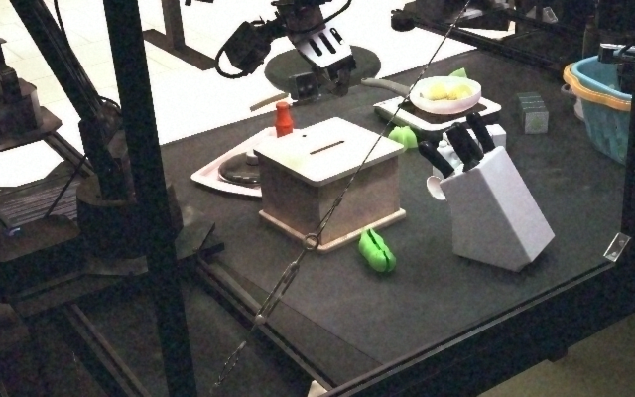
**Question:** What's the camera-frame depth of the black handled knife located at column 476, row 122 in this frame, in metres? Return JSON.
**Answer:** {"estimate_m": 1.21}

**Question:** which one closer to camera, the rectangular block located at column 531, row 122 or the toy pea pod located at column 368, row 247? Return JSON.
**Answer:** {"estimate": "toy pea pod"}

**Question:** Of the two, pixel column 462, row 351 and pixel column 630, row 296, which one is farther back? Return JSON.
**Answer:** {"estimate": "pixel column 630, row 296"}

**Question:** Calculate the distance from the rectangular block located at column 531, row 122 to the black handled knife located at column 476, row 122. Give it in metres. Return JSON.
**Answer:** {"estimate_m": 0.38}

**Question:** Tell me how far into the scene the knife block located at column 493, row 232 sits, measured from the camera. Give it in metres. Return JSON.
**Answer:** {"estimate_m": 1.19}

